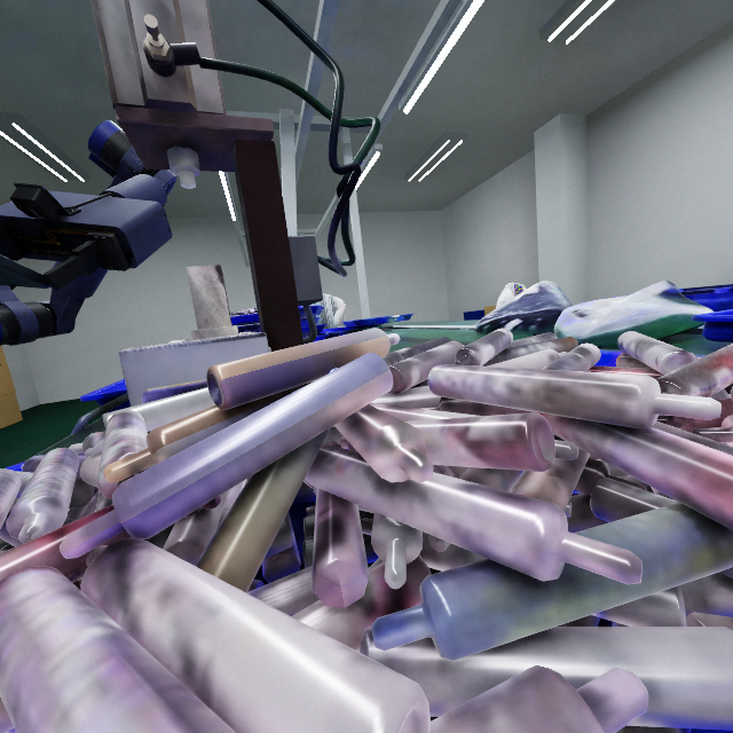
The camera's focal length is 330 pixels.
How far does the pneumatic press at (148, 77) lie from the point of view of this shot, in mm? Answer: 238
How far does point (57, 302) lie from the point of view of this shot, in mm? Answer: 595
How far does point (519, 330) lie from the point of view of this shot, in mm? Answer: 692
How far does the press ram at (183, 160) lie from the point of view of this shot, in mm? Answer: 281
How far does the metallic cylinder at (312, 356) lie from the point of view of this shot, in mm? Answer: 90
